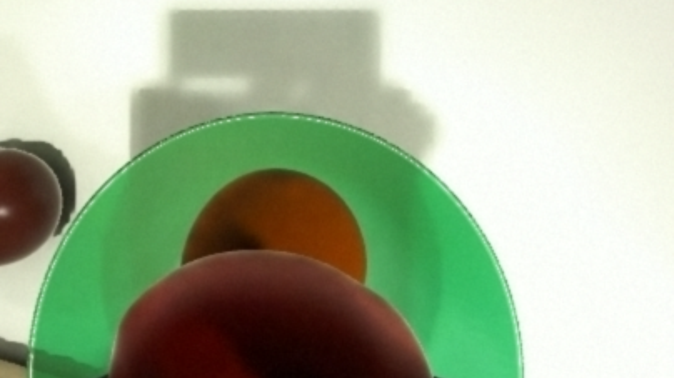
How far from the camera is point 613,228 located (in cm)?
27.5

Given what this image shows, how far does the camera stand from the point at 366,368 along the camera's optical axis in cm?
10.4

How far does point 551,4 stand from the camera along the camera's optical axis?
0.895 ft

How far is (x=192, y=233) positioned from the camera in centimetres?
19.3

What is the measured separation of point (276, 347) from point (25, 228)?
150 mm

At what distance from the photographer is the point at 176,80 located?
243 mm

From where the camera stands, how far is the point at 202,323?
0.326 feet

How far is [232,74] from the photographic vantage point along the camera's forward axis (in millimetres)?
247

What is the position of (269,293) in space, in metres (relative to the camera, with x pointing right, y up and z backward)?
(-0.014, -0.020, -0.106)

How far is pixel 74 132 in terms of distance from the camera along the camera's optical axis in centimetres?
23.5

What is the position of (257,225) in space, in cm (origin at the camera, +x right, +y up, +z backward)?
(-2.9, -1.2, -18.1)

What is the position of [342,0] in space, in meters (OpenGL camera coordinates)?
(0.002, 0.095, -0.257)

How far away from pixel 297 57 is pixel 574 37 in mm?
138

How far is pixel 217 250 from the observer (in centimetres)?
18.1

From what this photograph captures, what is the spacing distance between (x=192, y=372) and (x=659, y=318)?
0.25 m

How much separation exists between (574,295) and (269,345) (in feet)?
0.69

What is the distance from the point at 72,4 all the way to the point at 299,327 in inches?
8.56
